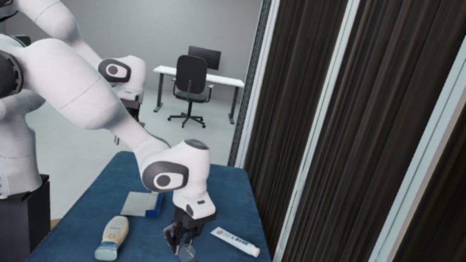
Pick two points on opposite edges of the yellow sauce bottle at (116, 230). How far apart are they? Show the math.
Real size ≈ 7.1 cm
Edge pixels: (105, 226), (126, 235)
Size in the image = sqrt((126 - 105)^2 + (235 - 226)^2) = 23 px
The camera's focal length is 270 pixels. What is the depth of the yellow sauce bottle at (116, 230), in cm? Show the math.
Depth = focal length * real size / size in the image = 270 * 7.1 / 23 = 83.3 cm
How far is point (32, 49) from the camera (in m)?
0.47
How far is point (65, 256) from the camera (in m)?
0.77
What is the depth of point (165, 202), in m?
1.11
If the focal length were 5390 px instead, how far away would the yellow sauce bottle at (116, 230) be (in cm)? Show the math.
Depth = focal length * real size / size in the image = 5390 * 7.1 / 23 = 1663.9 cm
